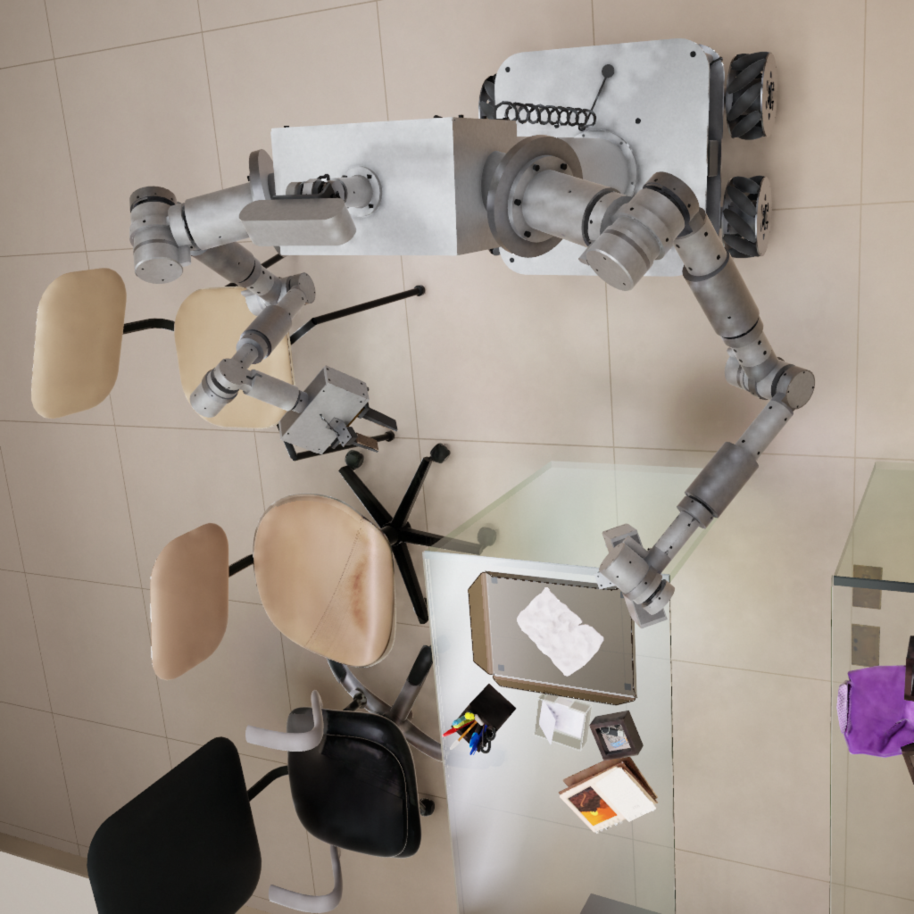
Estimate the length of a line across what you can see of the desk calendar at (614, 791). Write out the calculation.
Actual size ≈ 16.6 cm
Edges: (573, 811), (644, 778)
Apparent size = sqrt((644 - 573)^2 + (811 - 778)^2) = 78 px
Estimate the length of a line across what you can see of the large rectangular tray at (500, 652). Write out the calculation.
Actual size ≈ 35.3 cm
Edges: (470, 629), (635, 647)
Apparent size = sqrt((635 - 470)^2 + (647 - 629)^2) = 166 px
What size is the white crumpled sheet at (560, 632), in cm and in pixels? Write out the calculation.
Actual size ≈ 16.6 cm
Edges: (530, 602), (589, 661)
Apparent size = sqrt((589 - 530)^2 + (661 - 602)^2) = 83 px
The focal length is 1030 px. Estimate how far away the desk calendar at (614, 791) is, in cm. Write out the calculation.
Depth = focal length * actual size / apparent size = 1030 * 16.6 / 78 = 219.2 cm
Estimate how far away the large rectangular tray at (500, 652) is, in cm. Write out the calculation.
Depth = focal length * actual size / apparent size = 1030 * 35.3 / 166 = 219.0 cm
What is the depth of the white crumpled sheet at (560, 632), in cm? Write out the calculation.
Depth = focal length * actual size / apparent size = 1030 * 16.6 / 83 = 206.0 cm
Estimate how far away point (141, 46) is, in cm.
310.7
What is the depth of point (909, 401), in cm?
239.8
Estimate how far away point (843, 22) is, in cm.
225.9
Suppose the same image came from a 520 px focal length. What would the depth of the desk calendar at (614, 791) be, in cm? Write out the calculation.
Depth = focal length * actual size / apparent size = 520 * 16.6 / 78 = 110.7 cm
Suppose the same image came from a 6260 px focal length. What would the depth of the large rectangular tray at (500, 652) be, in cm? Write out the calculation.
Depth = focal length * actual size / apparent size = 6260 * 35.3 / 166 = 1331.2 cm
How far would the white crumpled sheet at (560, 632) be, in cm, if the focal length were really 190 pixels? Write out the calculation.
Depth = focal length * actual size / apparent size = 190 * 16.6 / 83 = 38.0 cm
